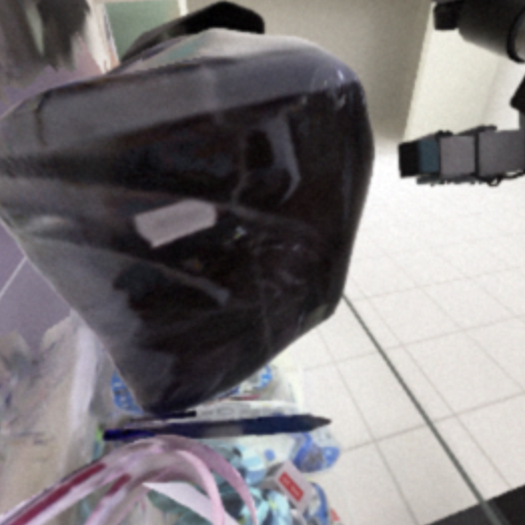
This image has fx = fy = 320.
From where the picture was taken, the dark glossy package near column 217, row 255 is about 5.2 inches away.
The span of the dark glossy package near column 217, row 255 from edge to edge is 5.7 inches.
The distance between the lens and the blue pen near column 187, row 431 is 7.0 inches.
